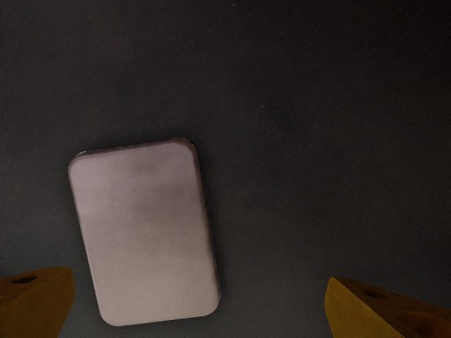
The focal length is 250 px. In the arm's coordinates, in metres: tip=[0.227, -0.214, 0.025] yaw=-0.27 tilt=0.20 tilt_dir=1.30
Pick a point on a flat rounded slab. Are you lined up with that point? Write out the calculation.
Flat rounded slab: pixel (168, 271)
Going straight down, the gripper lands at: (202, 240)
Gap right in the picture ~ -0.015 m
Gap up in the picture ~ -0.017 m
Picture right, in the arm's axes = (cos(yaw), sin(yaw)) = (cos(-0.27), sin(-0.27)) = (0.964, -0.267)
Picture up, in the arm's axes = (-sin(yaw), cos(yaw)) = (0.267, 0.964)
Move = gap right * picture right + gap up * picture up = -0.015 * (0.964, -0.267) + (-0.017) * (0.267, 0.964) = (-0.019, -0.012) m
Goal = tip + move = (0.227, -0.214) + (-0.019, -0.012) = (0.208, -0.226) m
Distance to move = sqrt((-0.019)**2 + (-0.012)**2) = 0.022 m
Lined up (within 0.02 m)? 0.022 >= 0.02, so no
